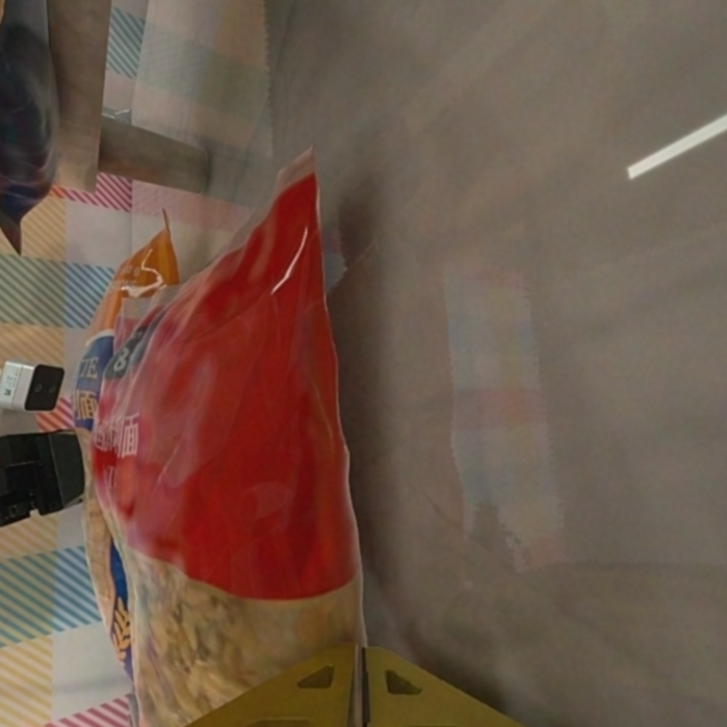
How far from the camera would you say point (600, 707) is? (Unit: cm)
5.5
Find the depth of the grey shelf seen at (125, 152). (Unit: cm)
20.5
Which lies at a shorter distance from the camera: point (461, 303) or point (637, 449)?
point (637, 449)
Taking 20 cm as the threshold, is point (296, 303) beyond it from the camera? (Y/N)
N.
Point (263, 306) is how far from the camera? (Unit: cm)
8.9
What's the z-distance of point (405, 360) from the camera? (Unit: cm)
9.0
